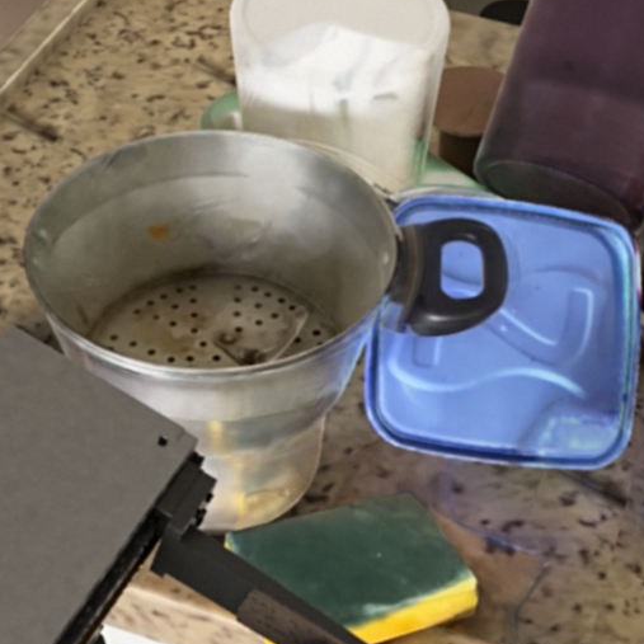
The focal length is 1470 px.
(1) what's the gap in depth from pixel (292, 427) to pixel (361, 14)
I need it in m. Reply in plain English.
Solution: Depth difference is 0.111m.
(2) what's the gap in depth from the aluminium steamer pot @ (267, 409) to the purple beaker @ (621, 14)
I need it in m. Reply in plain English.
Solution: Depth difference is 0.169m.
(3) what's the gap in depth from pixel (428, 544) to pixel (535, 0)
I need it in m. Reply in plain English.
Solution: Depth difference is 0.150m.
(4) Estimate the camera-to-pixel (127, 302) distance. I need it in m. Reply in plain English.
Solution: Around 0.806m.
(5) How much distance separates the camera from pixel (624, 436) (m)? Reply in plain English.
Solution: Depth: 0.799m.
